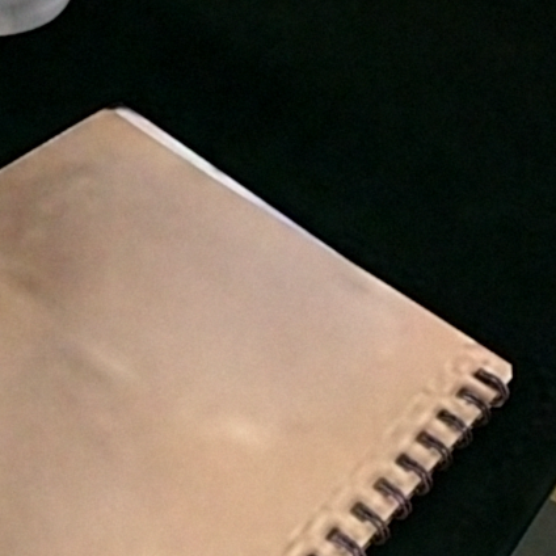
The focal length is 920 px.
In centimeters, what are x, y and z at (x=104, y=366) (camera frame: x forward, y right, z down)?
(22.3, -4.1, 2.2)

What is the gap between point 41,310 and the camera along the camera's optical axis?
0.234 metres

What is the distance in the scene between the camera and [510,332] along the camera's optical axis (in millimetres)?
245

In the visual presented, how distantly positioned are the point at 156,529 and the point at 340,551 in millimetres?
40

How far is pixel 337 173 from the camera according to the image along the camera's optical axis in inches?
11.16

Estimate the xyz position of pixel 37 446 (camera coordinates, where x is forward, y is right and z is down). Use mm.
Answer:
(208, -53, 38)

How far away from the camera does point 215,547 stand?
0.193m

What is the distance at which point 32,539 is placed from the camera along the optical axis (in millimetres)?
194

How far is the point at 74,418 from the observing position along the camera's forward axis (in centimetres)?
21.3

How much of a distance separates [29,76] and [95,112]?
0.027m

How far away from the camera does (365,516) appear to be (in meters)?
0.197

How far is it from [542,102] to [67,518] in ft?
0.683

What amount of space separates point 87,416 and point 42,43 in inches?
6.07

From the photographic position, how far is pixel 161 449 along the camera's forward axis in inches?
8.22

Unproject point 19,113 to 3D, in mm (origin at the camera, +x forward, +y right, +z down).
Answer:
(295, -78, -49)

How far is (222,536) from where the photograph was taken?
0.195 meters

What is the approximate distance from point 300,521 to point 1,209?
0.398 ft
